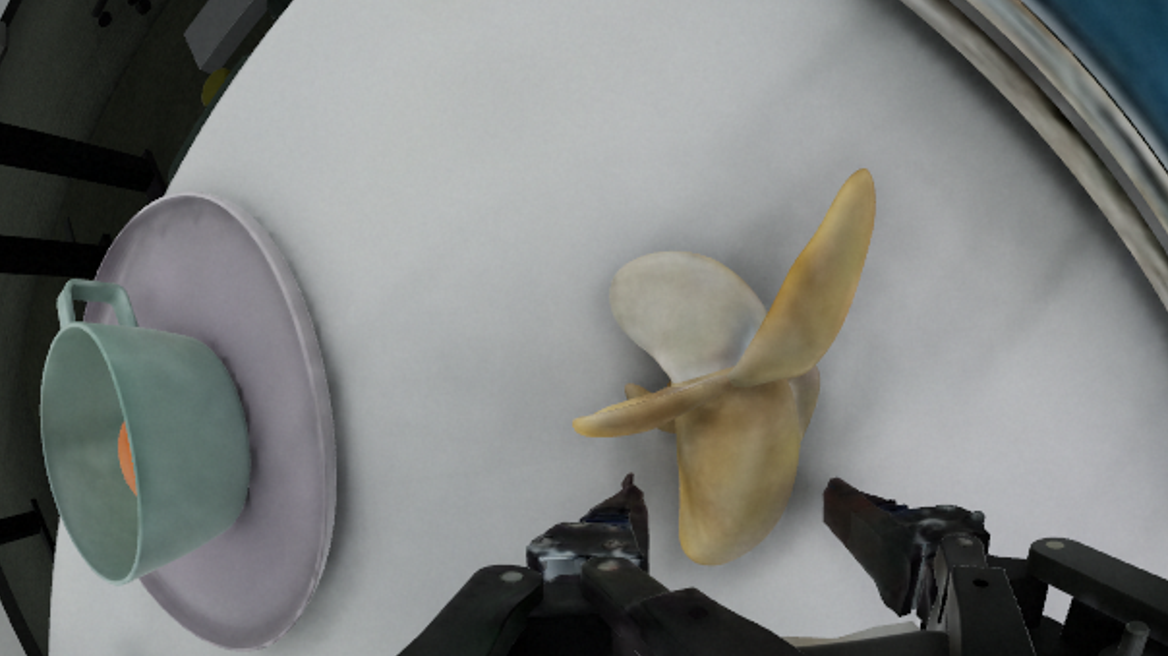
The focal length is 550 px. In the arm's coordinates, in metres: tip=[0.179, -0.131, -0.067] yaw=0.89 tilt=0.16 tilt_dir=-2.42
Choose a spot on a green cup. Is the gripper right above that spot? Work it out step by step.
Green cup: at (107, 386)
Going straight down, the gripper lands at: (731, 484)
Gap right in the image ≈ -0.341 m
Gap up in the image ≈ 0.035 m
Image right, in the arm's axes = (cos(yaw), sin(yaw)) = (cos(0.89), sin(0.89)) = (0.629, 0.777)
Image up, in the arm's axes = (-sin(yaw), cos(yaw)) = (-0.777, 0.629)
Move = gap right * image right + gap up * image up = -0.341 * (0.629, 0.777) + 0.035 * (-0.777, 0.629) = (-0.242, -0.243) m
New position = tip + move = (0.179, -0.131) + (-0.242, -0.243) = (-0.063, -0.374) m
Length of the move = sqrt((-0.242)^2 + (-0.243)^2) = 0.343 m
Lined up (within 0.02 m)? 0.343 >= 0.02, so no
